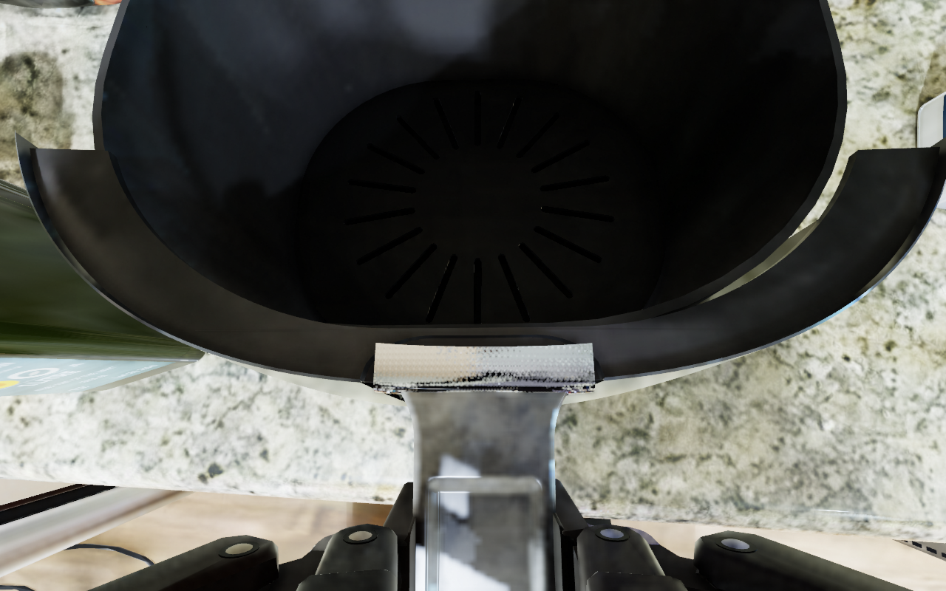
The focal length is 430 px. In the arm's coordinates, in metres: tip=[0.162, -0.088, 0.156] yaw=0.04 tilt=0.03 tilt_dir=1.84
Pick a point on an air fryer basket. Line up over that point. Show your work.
Air fryer basket: pixel (475, 180)
Spot straight below the gripper: (478, 439)
Gap right in the picture ≈ -0.001 m
Gap up in the picture ≈ 0.146 m
Picture right, in the arm's axes = (cos(yaw), sin(yaw)) = (cos(0.04), sin(0.04)) = (0.999, 0.040)
Picture up, in the arm's axes = (-sin(yaw), cos(yaw)) = (-0.040, 0.999)
Move = gap right * picture right + gap up * picture up = -0.001 * (0.999, 0.040) + 0.146 * (-0.040, 0.999) = (-0.007, 0.146) m
New position = tip + move = (0.162, -0.088) + (-0.007, 0.146) = (0.155, 0.058) m
Length of the move = sqrt((-0.007)^2 + 0.146^2) = 0.146 m
Already lined up (within 0.02 m)? 0.146 >= 0.02, so no
